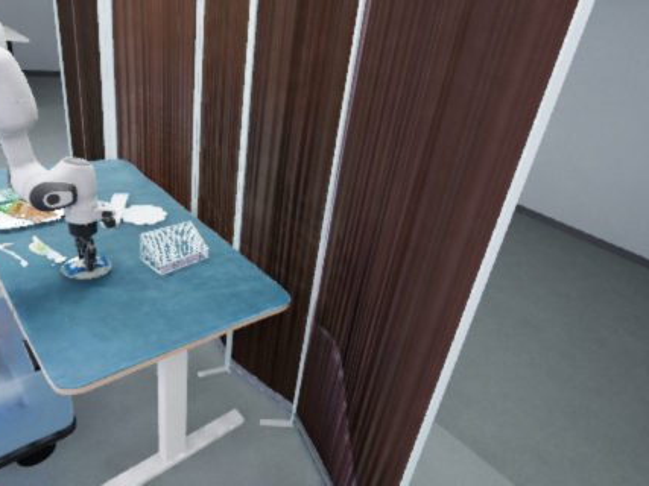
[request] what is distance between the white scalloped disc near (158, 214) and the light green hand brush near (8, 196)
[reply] Just about 0.54 m.
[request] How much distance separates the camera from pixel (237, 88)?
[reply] I'd say 1.61 m.
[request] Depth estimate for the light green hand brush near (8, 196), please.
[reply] Estimated at 1.77 m.
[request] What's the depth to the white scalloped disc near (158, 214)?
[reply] Looks like 1.83 m.
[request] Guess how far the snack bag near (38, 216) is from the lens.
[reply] I'd say 1.66 m.
